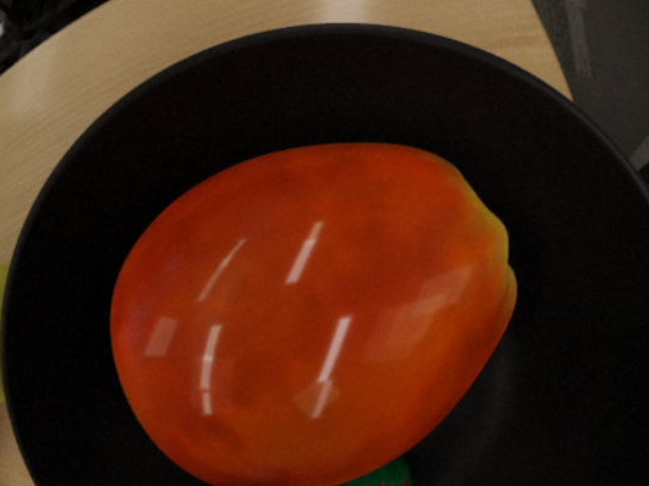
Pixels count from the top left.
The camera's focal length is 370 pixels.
**How much distance separates the camera from the orange-red toy fruit located at (259, 296), in cm?**
4.9

**closer one? the spot at pixel (3, 230) / the spot at pixel (352, 58)**
spot at pixel (352, 58)

**How far does the spot at pixel (424, 120) lie from the point of view of this shot, in cm?**
7.9

**Quick one: depth of the spot at pixel (319, 126), in cm?**
8.7

**How far is the spot at pixel (169, 21) from me, looking through this camera, in cm?**
12.9

